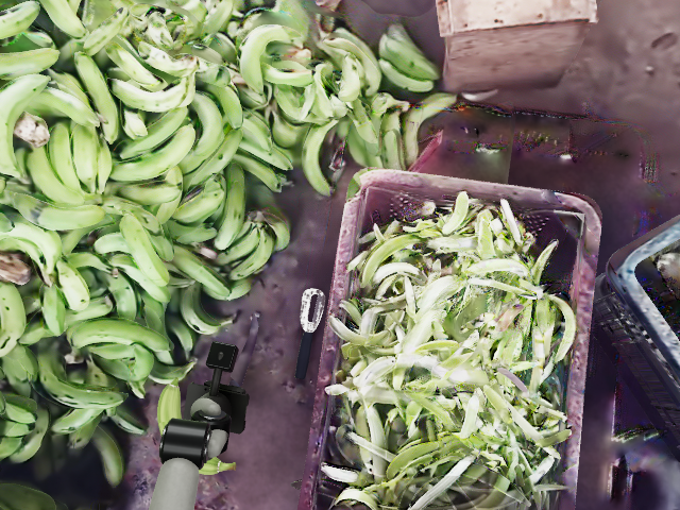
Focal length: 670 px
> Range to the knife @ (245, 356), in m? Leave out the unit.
1.185
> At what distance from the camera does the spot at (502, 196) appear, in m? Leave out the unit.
0.942
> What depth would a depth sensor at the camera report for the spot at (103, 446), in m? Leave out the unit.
1.171
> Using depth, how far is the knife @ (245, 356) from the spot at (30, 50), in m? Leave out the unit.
0.591
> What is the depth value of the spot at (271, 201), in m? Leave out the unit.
1.244
